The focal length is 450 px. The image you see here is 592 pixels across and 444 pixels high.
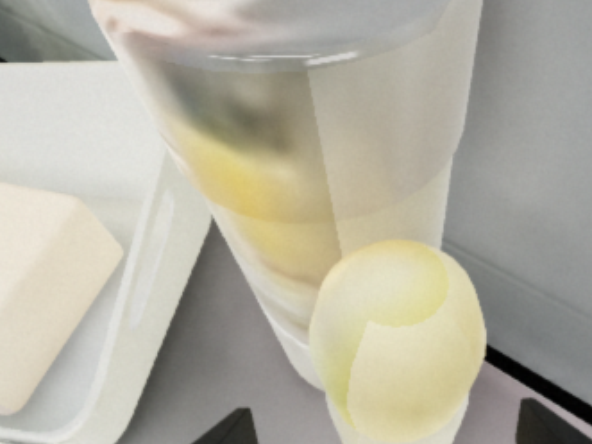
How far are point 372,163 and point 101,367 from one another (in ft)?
0.46

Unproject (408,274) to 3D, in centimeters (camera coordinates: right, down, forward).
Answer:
(2.5, 1.2, 9.4)

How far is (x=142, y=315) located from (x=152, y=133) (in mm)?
118

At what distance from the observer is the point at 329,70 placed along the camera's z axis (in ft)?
0.28

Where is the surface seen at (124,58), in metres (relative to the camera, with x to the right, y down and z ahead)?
(-0.030, -0.029, 0.104)

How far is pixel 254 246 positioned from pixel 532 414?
0.09 meters

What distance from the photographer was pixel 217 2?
101 mm

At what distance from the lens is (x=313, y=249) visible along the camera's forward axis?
12.6cm

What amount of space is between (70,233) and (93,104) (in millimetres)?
78

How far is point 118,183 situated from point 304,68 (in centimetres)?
28.2

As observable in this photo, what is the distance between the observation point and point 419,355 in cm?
9.0

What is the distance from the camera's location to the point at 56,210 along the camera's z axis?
275 mm

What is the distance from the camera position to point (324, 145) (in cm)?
9.7

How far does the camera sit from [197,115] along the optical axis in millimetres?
99

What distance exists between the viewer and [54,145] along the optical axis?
0.34 meters

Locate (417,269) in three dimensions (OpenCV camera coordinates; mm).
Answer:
(28, 11, 95)

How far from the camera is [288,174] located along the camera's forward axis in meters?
0.10
